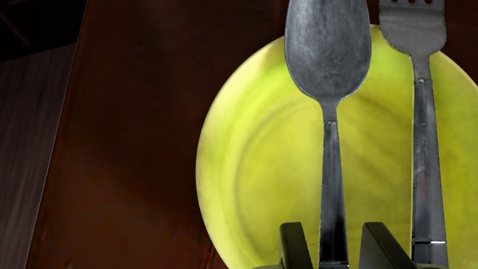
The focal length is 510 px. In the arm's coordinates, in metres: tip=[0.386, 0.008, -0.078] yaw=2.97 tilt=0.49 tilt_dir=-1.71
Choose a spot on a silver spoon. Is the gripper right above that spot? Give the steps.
Silver spoon: at (327, 74)
Where the gripper would land: (323, 249)
Error right in the picture: about 0.004 m
Error up in the picture: about 0.069 m
Picture right, in the arm's axes = (cos(yaw), sin(yaw)) = (cos(2.97), sin(2.97)) = (-0.985, 0.171)
Picture up, in the arm's axes = (-sin(yaw), cos(yaw)) = (-0.171, -0.985)
Move = error right * picture right + error up * picture up = 0.004 * (-0.985, 0.171) + 0.069 * (-0.171, -0.985) = (-0.016, -0.067) m
Target = tip + move = (0.386, 0.008) + (-0.016, -0.067) = (0.370, -0.059) m
Length of the move = sqrt((-0.016)^2 + (-0.067)^2) = 0.069 m
Lined up (within 0.02 m)? 0.069 >= 0.02, so no
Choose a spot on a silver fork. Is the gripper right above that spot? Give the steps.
Silver fork: at (423, 32)
Where the gripper would land: (323, 249)
Error right in the picture: about 0.043 m
Error up in the picture: about 0.085 m
Picture right, in the arm's axes = (cos(yaw), sin(yaw)) = (cos(2.97), sin(2.97)) = (-0.985, 0.171)
Picture up, in the arm's axes = (-sin(yaw), cos(yaw)) = (-0.171, -0.985)
Move = error right * picture right + error up * picture up = 0.043 * (-0.985, 0.171) + 0.085 * (-0.171, -0.985) = (-0.057, -0.076) m
Target = tip + move = (0.386, 0.008) + (-0.057, -0.076) = (0.329, -0.068) m
Length of the move = sqrt((-0.057)^2 + (-0.076)^2) = 0.095 m
Lined up (within 0.02 m)? 0.095 >= 0.02, so no
